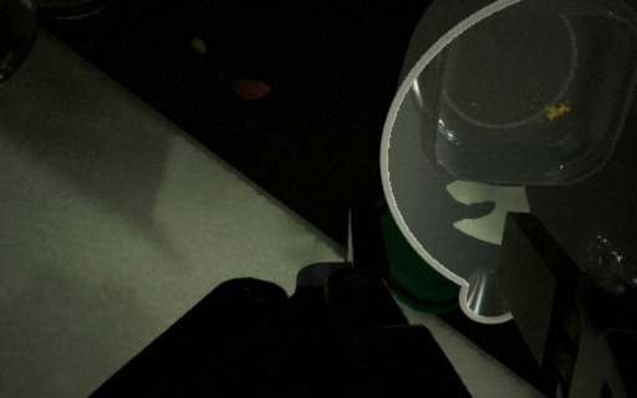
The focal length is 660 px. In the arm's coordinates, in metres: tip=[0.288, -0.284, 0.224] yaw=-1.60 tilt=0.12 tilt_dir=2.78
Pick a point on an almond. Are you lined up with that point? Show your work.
Almond: at (251, 87)
Where the gripper would land: (401, 83)
Offset right in the picture: about -0.073 m
Offset up in the picture: about -0.022 m
Picture right, in the arm's axes = (cos(yaw), sin(yaw)) = (cos(-1.60), sin(-1.60)) = (-0.029, -1.000)
Picture up, in the arm's axes = (-sin(yaw), cos(yaw)) = (1.000, -0.029)
Move = offset right * picture right + offset up * picture up = -0.073 * (-0.029, -1.000) + (-0.022) * (1.000, -0.029) = (-0.020, 0.074) m
Target = tip + move = (0.288, -0.284) + (-0.020, 0.074) = (0.268, -0.210) m
Distance to move = sqrt((-0.020)^2 + 0.074^2) = 0.077 m
Lined up (within 0.02 m)? 0.077 >= 0.02, so no
